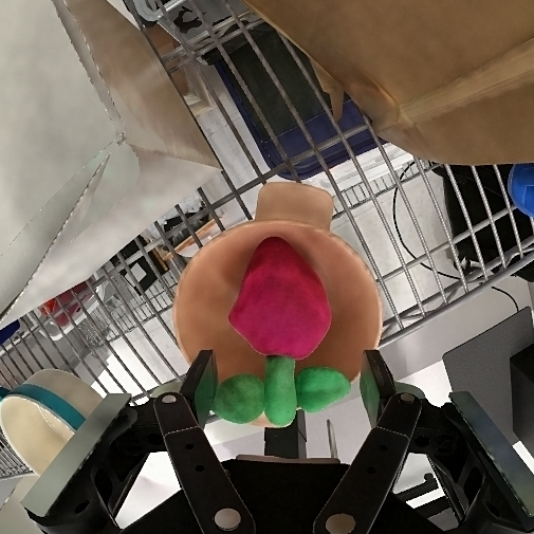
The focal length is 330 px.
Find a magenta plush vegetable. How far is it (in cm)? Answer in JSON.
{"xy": [284, 293], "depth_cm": 18.2}
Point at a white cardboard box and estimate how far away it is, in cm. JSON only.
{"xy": [22, 188], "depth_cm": 7.4}
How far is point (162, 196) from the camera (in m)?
0.15
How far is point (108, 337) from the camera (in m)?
1.06
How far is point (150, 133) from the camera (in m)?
0.10
